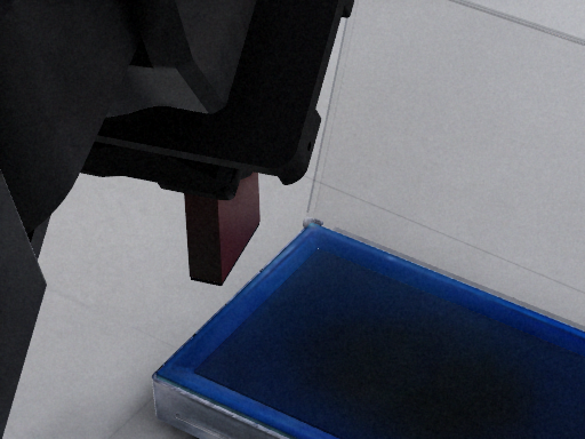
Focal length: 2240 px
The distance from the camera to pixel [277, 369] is 657 mm.
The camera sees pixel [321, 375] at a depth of 654 mm.
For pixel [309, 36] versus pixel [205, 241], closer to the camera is pixel [309, 36].
